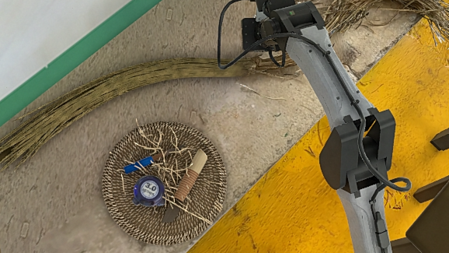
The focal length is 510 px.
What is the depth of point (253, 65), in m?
1.08
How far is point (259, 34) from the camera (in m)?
0.97
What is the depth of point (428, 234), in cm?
107.6
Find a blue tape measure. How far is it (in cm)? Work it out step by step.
Position in the image: (154, 194)
Edges: (133, 190), (164, 190)
Apparent size = 164 - 133 = 31 px
Actual size ≈ 5.8 cm
Depth = focal length × actual size / apparent size = 510 × 5.8 / 31 = 95.4 cm
